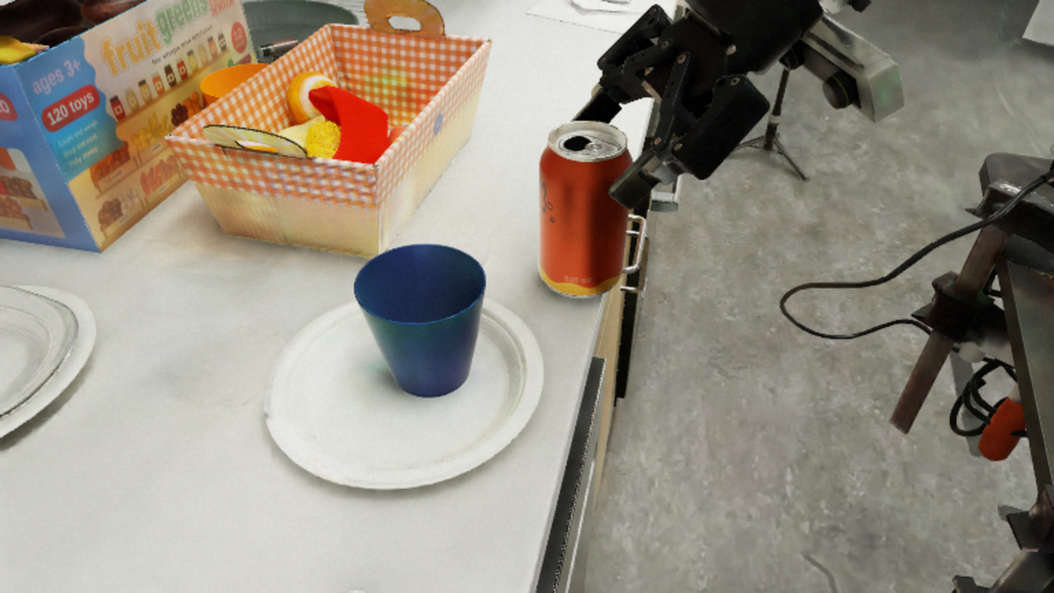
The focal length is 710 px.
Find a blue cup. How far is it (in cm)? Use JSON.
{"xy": [424, 283], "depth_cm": 47.8}
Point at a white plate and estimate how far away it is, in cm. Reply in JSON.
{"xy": [314, 378], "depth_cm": 47.6}
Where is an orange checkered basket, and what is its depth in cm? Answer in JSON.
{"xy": [435, 80], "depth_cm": 71.7}
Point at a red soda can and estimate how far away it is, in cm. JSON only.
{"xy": [597, 220], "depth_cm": 48.8}
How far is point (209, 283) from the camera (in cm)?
55.8
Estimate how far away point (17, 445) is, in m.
0.437
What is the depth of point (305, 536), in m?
0.389
